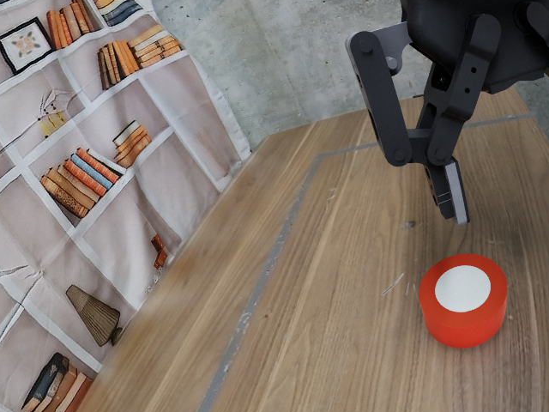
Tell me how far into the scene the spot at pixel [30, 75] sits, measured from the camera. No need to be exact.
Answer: 47 cm
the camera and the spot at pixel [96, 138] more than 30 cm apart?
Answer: yes
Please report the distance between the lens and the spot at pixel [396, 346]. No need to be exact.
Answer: 31 cm
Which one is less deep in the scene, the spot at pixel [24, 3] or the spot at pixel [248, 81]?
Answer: the spot at pixel [24, 3]
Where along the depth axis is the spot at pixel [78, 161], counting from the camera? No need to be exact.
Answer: 55 cm
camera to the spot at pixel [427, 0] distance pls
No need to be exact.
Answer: 10 cm
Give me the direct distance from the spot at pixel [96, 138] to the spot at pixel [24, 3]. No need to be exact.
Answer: 35 cm
